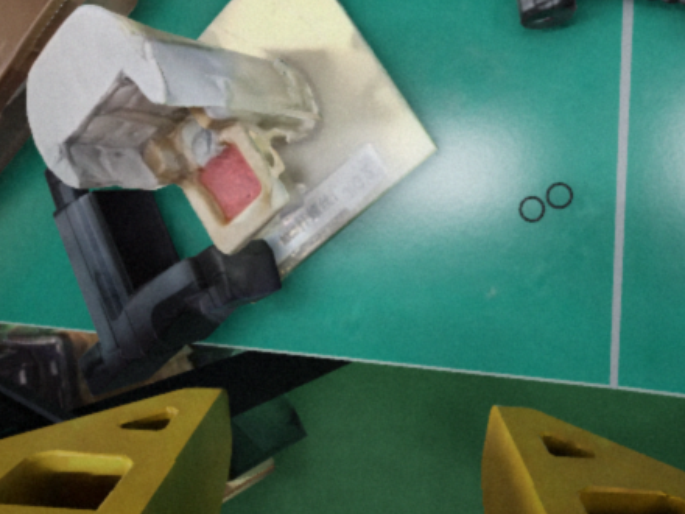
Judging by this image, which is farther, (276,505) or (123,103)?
(276,505)

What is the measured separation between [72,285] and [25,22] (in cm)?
18.8

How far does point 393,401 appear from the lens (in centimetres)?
122.4

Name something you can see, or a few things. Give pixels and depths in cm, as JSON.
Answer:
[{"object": "black clamp assembly", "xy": [142, 281], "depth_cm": 43.1}]

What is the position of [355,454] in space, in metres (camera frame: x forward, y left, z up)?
(1.268, -0.024, -0.349)

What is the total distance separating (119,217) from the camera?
439 mm

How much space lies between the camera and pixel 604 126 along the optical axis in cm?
33.8

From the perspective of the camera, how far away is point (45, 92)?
0.316 m

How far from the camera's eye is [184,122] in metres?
0.352

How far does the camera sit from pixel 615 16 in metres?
0.332

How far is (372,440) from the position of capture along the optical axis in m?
1.249

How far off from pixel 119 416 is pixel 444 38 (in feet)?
1.071

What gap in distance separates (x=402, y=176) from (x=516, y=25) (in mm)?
94

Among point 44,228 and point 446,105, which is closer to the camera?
point 446,105

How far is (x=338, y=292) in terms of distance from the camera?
0.415 meters

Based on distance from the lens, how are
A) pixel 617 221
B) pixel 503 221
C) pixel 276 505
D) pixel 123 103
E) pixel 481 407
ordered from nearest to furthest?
pixel 123 103 < pixel 617 221 < pixel 503 221 < pixel 481 407 < pixel 276 505

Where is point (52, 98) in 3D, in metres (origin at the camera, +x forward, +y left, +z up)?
(0.315, 0.126, 0.068)
